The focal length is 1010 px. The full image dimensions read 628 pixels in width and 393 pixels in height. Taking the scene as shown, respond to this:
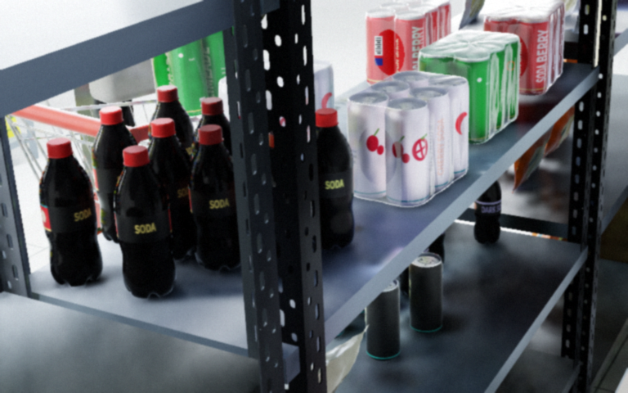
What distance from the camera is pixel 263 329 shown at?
0.95m

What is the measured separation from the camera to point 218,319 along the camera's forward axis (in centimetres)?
108.3

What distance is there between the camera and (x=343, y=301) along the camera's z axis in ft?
3.64

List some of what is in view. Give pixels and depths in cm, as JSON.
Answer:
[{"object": "dark soda bottle", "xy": [132, 202], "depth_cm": 108.3}, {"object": "shopping cart", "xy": [65, 119], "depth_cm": 152.2}, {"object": "white can pack", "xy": [398, 156], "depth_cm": 131.3}, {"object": "dark can", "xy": [419, 314], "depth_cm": 176.2}]

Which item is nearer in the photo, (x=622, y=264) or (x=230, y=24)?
(x=230, y=24)

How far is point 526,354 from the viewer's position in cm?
222.1

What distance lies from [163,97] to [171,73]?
0.35 metres

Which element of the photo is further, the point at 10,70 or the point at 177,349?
the point at 177,349

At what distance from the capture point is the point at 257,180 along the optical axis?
90.1 centimetres

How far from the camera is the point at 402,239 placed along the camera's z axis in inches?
49.21

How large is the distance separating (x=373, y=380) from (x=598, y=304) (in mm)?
1167

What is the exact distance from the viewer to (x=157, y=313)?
43.42 inches

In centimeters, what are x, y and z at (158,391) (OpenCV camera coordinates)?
(-14.8, 18.5, 96.0)

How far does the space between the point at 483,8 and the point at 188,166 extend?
4.219 ft

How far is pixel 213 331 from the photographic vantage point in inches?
41.78

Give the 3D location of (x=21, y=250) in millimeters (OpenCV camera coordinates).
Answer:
(-329, 61, 1140)

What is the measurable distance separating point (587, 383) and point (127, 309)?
141.6cm

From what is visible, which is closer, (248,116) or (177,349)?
(248,116)
